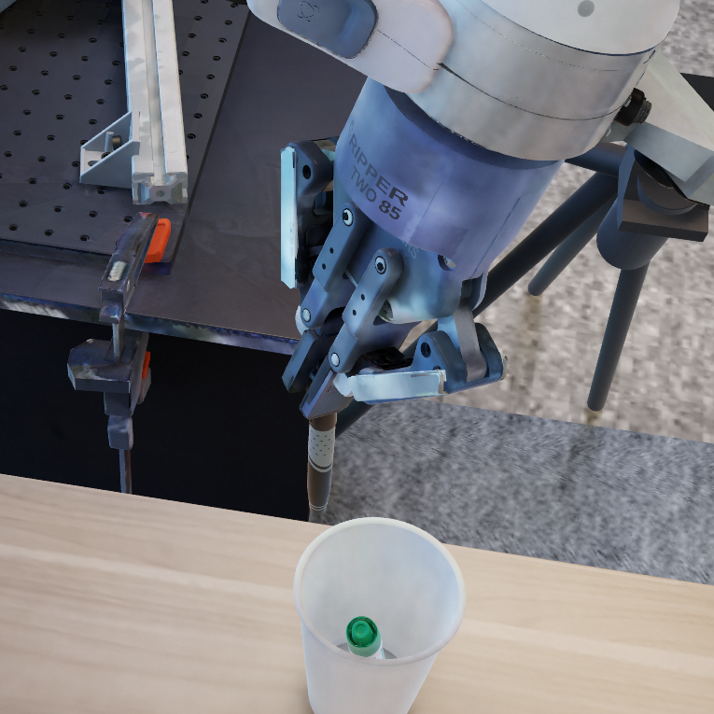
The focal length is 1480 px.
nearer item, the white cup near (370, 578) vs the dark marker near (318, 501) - The dark marker.
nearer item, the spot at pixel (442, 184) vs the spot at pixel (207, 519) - The spot at pixel (442, 184).
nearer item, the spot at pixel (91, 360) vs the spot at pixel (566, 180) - The spot at pixel (91, 360).
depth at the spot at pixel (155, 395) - 112.1 centimetres.
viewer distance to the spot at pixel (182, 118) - 109.0 centimetres.
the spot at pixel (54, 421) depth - 116.7 centimetres.
